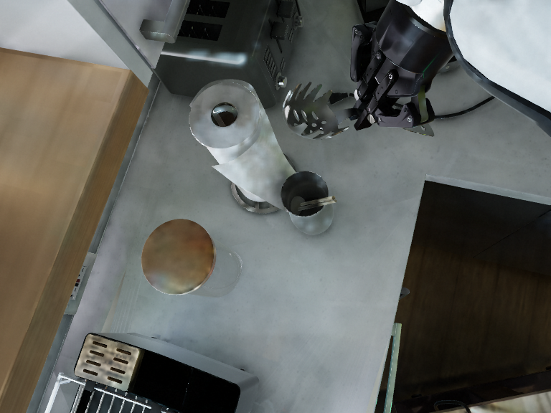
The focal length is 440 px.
<question>What distance is the metallic container at (302, 183) from the camera at?</question>
<answer>~31.3 in</answer>
<question>Using depth, how far is the steel pasta server at (295, 104) from the steel roll holder at (234, 191)?</question>
<answer>~18.8 in</answer>
<question>Report the depth value at point (449, 299).</question>
<answer>~64.9 in</answer>
